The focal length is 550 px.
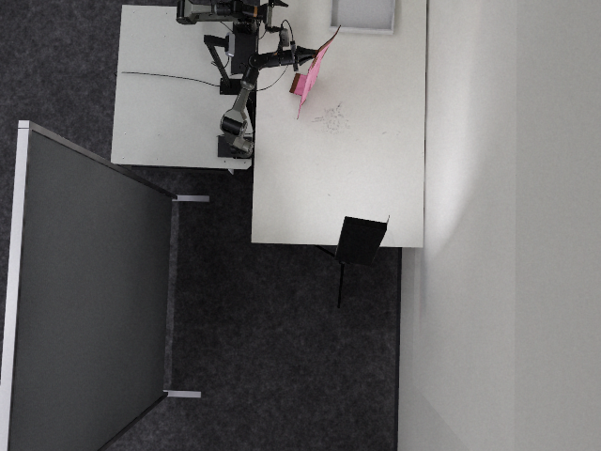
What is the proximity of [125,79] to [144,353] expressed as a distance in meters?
1.355

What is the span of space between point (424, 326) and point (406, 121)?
0.954 m

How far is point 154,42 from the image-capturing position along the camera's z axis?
8.664ft

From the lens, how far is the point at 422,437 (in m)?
2.455

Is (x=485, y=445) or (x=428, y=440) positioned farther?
(x=428, y=440)

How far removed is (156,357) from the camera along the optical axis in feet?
9.771

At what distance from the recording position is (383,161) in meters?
2.570

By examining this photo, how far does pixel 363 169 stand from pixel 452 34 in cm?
71.2

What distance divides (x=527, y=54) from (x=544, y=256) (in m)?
0.507

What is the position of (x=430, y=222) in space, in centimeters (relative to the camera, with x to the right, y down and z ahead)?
(57.7, -1.5, 242.7)

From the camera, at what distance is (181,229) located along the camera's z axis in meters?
3.327

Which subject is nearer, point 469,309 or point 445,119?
point 469,309

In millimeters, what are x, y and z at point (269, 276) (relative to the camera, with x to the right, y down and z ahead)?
(-184, 308, 3292)

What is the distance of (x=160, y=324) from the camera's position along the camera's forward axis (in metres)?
3.033

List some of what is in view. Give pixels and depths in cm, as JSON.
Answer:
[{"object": "trousers", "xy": [302, 83], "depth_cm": 259.7}]

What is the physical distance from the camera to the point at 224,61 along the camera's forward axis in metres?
2.624

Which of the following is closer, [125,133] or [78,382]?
[78,382]

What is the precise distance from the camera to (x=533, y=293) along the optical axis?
1.259 metres
